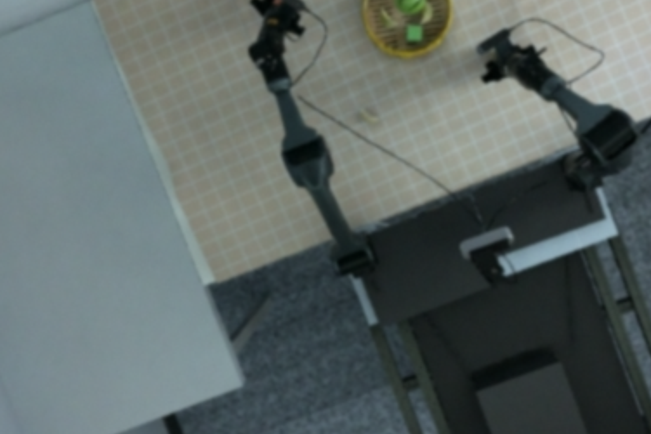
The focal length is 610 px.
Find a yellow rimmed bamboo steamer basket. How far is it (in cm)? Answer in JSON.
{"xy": [447, 4], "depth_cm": 151.6}
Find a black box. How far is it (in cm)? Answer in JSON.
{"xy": [523, 419], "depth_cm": 154.1}
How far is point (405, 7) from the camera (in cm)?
146.1
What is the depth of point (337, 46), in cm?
155.3
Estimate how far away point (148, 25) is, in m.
1.563
